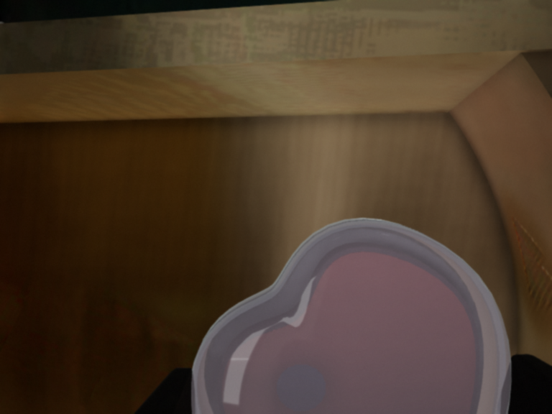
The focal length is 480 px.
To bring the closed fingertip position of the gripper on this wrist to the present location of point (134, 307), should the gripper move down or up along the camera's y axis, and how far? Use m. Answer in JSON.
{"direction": "down", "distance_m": 0.021}

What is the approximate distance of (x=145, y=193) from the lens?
24.5 centimetres

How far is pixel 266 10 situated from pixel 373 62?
3.1 centimetres

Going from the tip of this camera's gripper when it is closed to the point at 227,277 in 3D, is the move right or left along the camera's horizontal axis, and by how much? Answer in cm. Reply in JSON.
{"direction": "left", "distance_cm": 3.7}

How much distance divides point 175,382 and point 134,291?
0.607 ft

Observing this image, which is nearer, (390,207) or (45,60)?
(45,60)

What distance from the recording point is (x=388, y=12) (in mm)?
120

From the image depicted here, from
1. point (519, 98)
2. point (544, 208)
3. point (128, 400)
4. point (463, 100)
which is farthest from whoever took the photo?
point (128, 400)

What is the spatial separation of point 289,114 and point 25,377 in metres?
0.202

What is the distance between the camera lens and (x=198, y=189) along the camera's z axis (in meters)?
0.240

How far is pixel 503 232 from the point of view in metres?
0.215

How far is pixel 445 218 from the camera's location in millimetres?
219

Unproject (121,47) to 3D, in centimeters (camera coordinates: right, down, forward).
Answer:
(-4.3, -4.4, 13.3)

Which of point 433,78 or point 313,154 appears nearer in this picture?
point 433,78

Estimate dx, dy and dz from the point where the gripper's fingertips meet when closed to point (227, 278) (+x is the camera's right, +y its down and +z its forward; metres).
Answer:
(-0.037, 0.004, 0.156)

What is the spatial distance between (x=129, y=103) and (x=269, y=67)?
85 millimetres

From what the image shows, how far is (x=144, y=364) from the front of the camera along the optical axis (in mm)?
250

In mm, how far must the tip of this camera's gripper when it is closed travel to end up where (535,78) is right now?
89

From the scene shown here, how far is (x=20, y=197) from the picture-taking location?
0.846 ft

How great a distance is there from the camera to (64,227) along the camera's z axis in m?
0.254

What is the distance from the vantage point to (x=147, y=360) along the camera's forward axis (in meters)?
0.250

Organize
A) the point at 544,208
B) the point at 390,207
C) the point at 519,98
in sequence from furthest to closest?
1. the point at 390,207
2. the point at 544,208
3. the point at 519,98

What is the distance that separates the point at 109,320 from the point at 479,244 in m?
0.188

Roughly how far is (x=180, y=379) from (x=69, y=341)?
21.1 cm

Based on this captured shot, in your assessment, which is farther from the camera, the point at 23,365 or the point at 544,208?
the point at 23,365

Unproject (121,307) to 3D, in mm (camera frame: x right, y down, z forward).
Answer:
(-81, 53, 251)

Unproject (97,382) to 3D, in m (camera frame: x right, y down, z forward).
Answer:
(-0.095, 0.094, 0.256)
